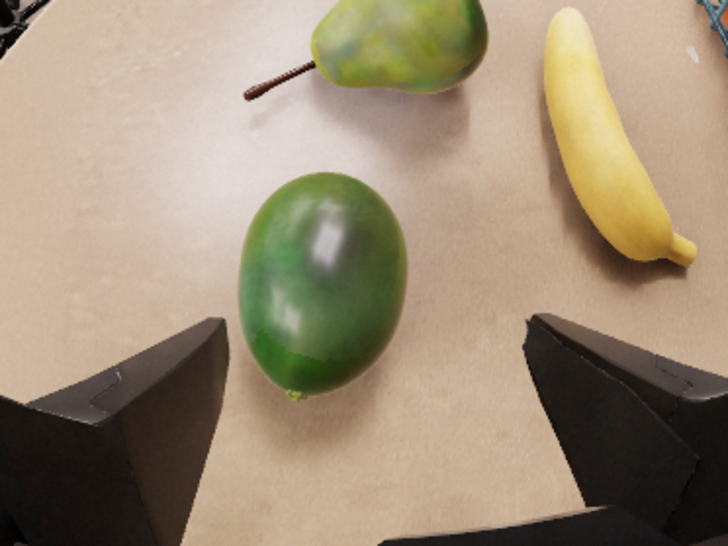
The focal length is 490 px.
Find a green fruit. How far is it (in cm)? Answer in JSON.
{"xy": [319, 294], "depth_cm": 13.8}
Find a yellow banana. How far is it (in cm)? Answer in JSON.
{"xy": [582, 83], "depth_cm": 20.8}
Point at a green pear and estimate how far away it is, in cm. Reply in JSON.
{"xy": [415, 42], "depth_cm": 18.5}
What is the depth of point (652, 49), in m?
0.28
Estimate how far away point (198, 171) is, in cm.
21.0
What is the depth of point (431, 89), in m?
0.21
